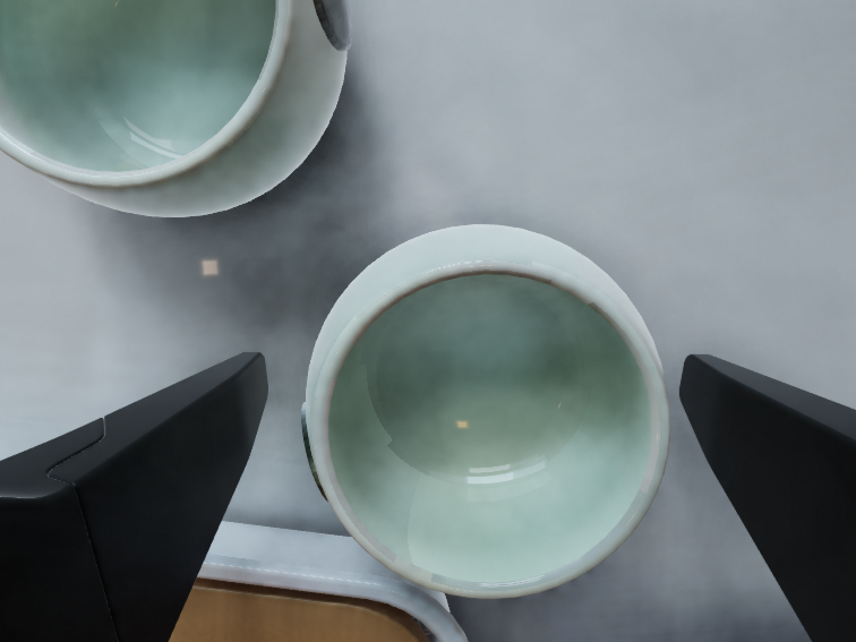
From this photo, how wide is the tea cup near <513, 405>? 5.8 cm
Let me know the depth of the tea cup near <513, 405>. 12.1 cm
